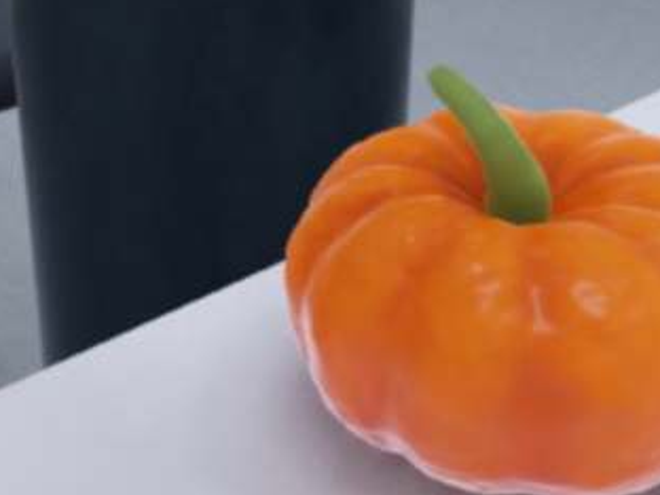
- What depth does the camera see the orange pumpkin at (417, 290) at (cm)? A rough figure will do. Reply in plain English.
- Along the camera's viewing axis, the orange pumpkin at (417, 290) is 20 cm out.
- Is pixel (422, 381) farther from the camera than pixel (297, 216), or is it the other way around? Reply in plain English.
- In this photo, of pixel (422, 381) and pixel (297, 216), the more distant one is pixel (297, 216).
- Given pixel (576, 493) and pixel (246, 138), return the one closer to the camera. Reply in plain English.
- Of pixel (576, 493) and pixel (246, 138), the shallower in depth is pixel (576, 493).
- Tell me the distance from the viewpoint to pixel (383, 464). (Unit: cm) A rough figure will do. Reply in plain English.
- The camera sees pixel (383, 464) at a depth of 23 cm.
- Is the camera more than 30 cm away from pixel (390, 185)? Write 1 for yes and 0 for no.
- 0
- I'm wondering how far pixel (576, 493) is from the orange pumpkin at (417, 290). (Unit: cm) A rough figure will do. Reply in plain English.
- In the real scene, the orange pumpkin at (417, 290) and pixel (576, 493) are separated by 4 cm, point to point.
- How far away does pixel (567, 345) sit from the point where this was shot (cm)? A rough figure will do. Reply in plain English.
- Along the camera's viewing axis, pixel (567, 345) is 20 cm out.
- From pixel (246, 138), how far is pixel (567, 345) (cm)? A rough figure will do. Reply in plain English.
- The straight-line distance between pixel (246, 138) and pixel (567, 345) is 30 cm.
